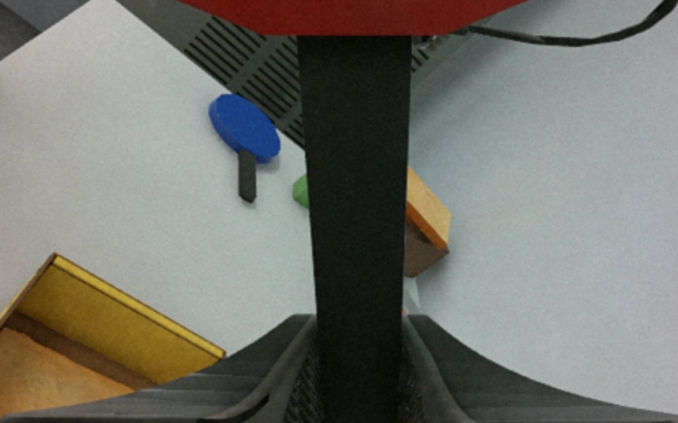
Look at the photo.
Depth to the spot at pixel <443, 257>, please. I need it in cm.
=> 80.9 cm
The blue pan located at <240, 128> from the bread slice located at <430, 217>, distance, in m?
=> 0.295 m
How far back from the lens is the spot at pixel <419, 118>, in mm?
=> 1186 mm
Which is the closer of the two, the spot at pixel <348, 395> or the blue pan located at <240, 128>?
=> the spot at pixel <348, 395>
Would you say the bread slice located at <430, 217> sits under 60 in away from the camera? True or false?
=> true
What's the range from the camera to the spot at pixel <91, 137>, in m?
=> 0.521 m
